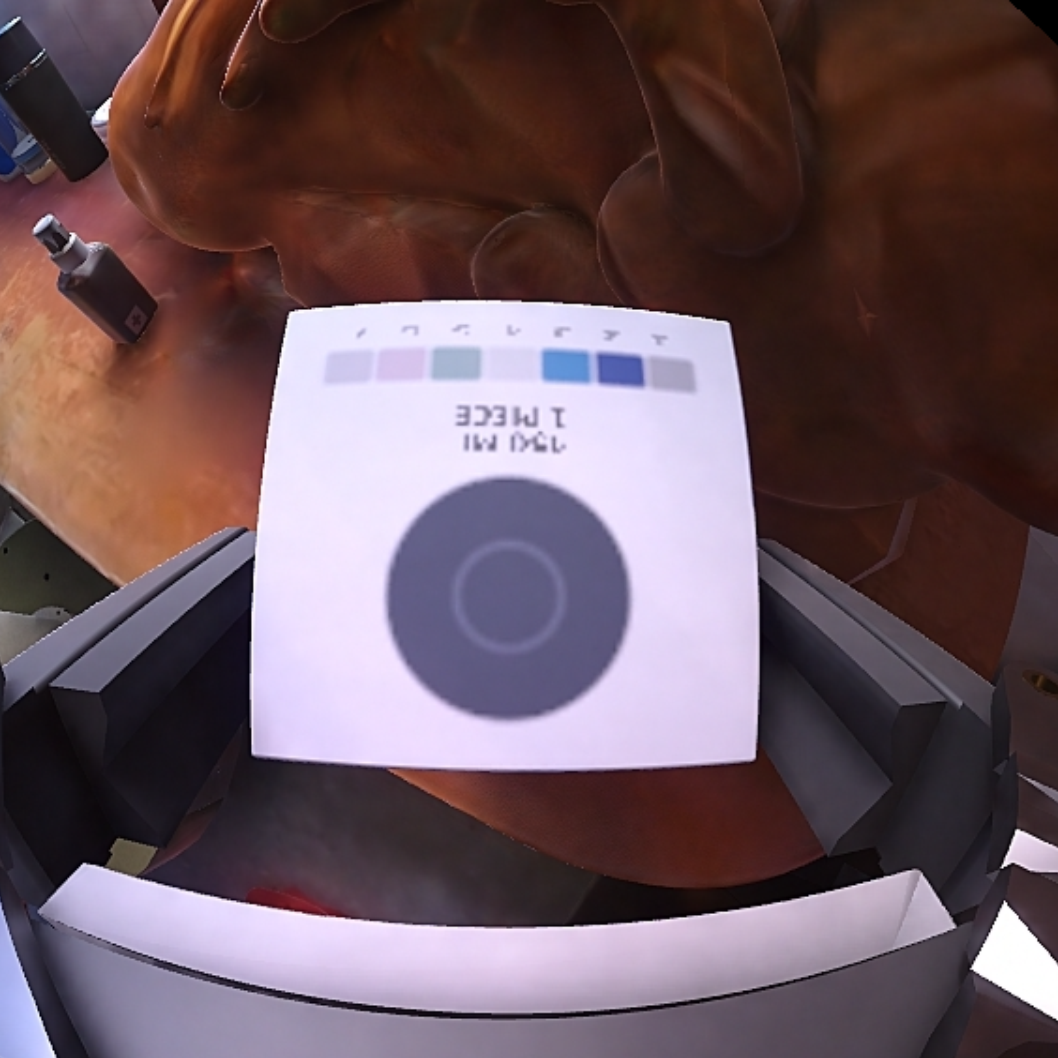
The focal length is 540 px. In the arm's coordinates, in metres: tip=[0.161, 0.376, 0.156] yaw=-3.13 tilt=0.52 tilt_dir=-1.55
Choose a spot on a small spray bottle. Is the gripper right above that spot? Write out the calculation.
Small spray bottle: pixel (94, 284)
Spot straight below the gripper: (495, 628)
Gap right in the image ≈ -0.285 m
Gap up in the image ≈ 0.222 m
Image right, in the arm's axes = (cos(yaw), sin(yaw)) = (cos(-3.13), sin(-3.13)) = (-1.000, -0.012)
Image up, in the arm's axes = (-sin(yaw), cos(yaw)) = (0.012, -1.000)
Move = gap right * image right + gap up * image up = -0.285 * (-1.000, -0.012) + 0.222 * (0.012, -1.000) = (0.288, -0.219) m
New position = tip + move = (0.161, 0.376) + (0.288, -0.219) = (0.449, 0.157) m
Distance to move = sqrt(0.288^2 + (-0.219)^2) = 0.362 m
Lined up (within 0.02 m)? 0.362 >= 0.02, so no
